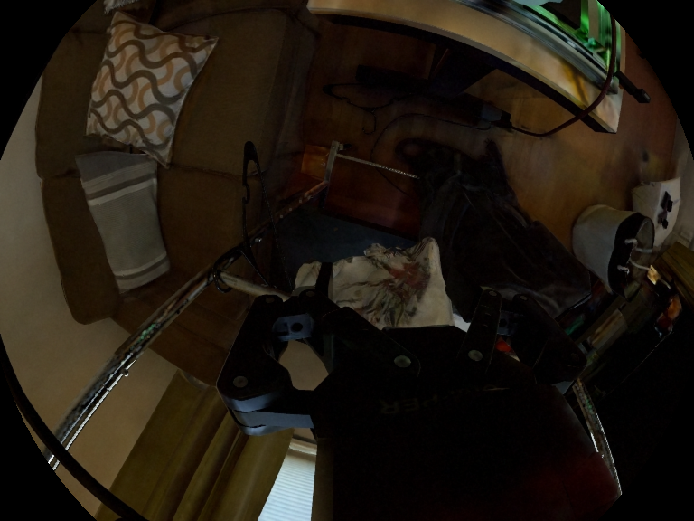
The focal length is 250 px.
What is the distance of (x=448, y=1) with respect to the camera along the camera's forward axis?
8.40 inches

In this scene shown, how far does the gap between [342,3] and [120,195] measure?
903mm

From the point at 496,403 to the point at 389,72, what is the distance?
1.05 m

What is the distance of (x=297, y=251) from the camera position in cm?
78.0

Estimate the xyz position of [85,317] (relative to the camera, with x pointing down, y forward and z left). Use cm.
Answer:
(25.6, 65.6, 118.8)

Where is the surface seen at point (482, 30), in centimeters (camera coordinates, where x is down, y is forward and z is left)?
(-36.2, 22.8, -21.4)

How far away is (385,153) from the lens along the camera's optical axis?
3.305 feet

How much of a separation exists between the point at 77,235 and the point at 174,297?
0.92 metres

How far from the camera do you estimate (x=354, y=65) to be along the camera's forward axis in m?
0.84

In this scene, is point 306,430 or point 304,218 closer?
point 304,218

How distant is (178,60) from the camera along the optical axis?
1.390 ft

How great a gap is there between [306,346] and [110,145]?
57.60 inches

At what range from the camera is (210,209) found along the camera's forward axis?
0.74 m

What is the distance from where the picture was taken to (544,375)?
0.07m

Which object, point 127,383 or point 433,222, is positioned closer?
point 433,222

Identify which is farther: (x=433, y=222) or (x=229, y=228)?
(x=229, y=228)

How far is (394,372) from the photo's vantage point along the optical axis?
0.217 feet
